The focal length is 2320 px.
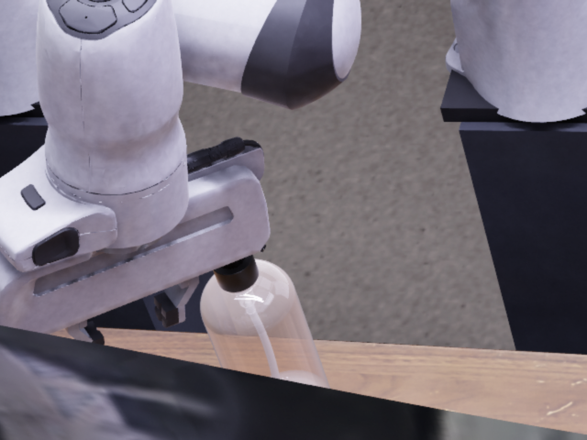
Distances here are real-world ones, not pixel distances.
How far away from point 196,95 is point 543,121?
1.528 m

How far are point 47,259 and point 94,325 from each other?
4.89 inches

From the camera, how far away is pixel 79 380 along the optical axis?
0.766 meters

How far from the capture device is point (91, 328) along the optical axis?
5.060ft

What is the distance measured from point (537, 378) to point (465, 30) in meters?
0.332

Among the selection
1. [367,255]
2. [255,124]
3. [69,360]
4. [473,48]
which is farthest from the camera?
[255,124]

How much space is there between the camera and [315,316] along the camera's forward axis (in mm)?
3038

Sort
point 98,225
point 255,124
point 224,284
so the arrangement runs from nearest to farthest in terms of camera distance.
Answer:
point 98,225 → point 224,284 → point 255,124

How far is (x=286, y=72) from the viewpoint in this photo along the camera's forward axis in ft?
4.633

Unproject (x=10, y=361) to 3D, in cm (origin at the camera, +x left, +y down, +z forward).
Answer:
(9.4, 4.7, 77.3)

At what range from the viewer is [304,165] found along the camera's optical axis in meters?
3.242

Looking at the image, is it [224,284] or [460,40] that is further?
[460,40]

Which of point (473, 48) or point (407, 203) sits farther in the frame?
point (407, 203)

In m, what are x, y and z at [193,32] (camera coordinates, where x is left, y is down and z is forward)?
(0.062, -0.115, 1.423)

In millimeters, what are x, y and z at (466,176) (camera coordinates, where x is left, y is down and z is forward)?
(-235, -59, 3151)

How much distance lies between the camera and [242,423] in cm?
75.0

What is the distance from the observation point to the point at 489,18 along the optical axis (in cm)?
187.4

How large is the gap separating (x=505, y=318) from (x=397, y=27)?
60.9 cm

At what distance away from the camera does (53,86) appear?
137.5 centimetres

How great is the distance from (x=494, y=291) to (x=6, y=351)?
225.8 centimetres

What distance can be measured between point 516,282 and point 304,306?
3.282 ft

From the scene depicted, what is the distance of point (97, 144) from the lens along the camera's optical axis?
54.72 inches

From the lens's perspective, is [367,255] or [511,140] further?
[367,255]
